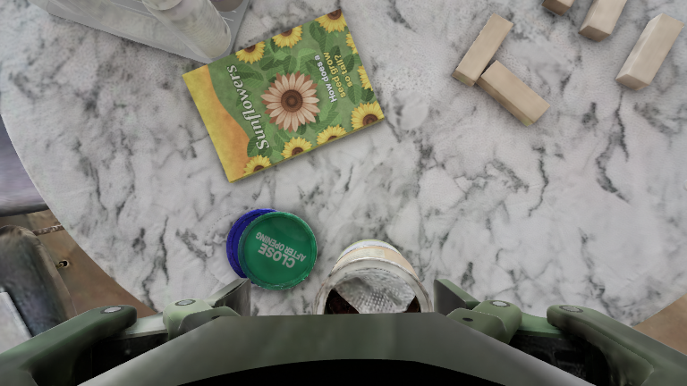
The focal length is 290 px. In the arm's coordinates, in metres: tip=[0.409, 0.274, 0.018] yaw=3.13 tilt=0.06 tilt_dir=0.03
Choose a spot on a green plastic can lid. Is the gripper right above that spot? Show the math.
Green plastic can lid: at (268, 255)
Going straight down, the gripper lands at: (348, 267)
Error right in the picture ≈ -0.093 m
Error up in the picture ≈ -0.011 m, ignoring height (the point only appears above the landing spot because of the viewpoint)
Picture right, in the arm's axes = (cos(yaw), sin(yaw)) = (cos(3.13), sin(3.13)) = (-1.000, 0.012)
Picture up, in the arm's axes = (-sin(yaw), cos(yaw)) = (-0.012, -1.000)
Move = error right * picture right + error up * picture up = -0.093 * (-1.000, 0.012) + (-0.011) * (-0.012, -1.000) = (0.093, 0.010) m
New position = tip + move = (0.409, 0.274) + (0.093, 0.010) = (0.502, 0.284) m
Distance to move = sqrt(0.093^2 + 0.010^2) = 0.094 m
Lined up (within 0.02 m)? 0.094 >= 0.02, so no
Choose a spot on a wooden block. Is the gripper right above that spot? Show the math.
Wooden block: at (504, 80)
Going straight down, the gripper lands at: (348, 267)
Error right in the picture ≈ 0.161 m
Error up in the picture ≈ 0.179 m
Picture right, in the arm's axes = (cos(yaw), sin(yaw)) = (cos(3.13), sin(3.13)) = (-1.000, 0.012)
Picture up, in the arm's axes = (-sin(yaw), cos(yaw)) = (-0.012, -1.000)
Move = error right * picture right + error up * picture up = 0.161 * (-1.000, 0.012) + 0.179 * (-0.012, -1.000) = (-0.163, -0.177) m
New position = tip + move = (0.409, 0.274) + (-0.163, -0.177) = (0.246, 0.097) m
Distance to move = sqrt((-0.163)^2 + (-0.177)^2) = 0.241 m
Lined up (within 0.02 m)? 0.241 >= 0.02, so no
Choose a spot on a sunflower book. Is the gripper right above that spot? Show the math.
Sunflower book: at (275, 83)
Going straight down, the gripper lands at: (348, 267)
Error right in the picture ≈ -0.086 m
Error up in the picture ≈ 0.181 m
Picture right, in the arm's axes = (cos(yaw), sin(yaw)) = (cos(3.13), sin(3.13)) = (-1.000, 0.012)
Picture up, in the arm's axes = (-sin(yaw), cos(yaw)) = (-0.012, -1.000)
Move = error right * picture right + error up * picture up = -0.086 * (-1.000, 0.012) + 0.181 * (-0.012, -1.000) = (0.084, -0.182) m
New position = tip + move = (0.409, 0.274) + (0.084, -0.182) = (0.493, 0.092) m
Distance to move = sqrt(0.084^2 + (-0.182)^2) = 0.200 m
Lined up (within 0.02 m)? 0.200 >= 0.02, so no
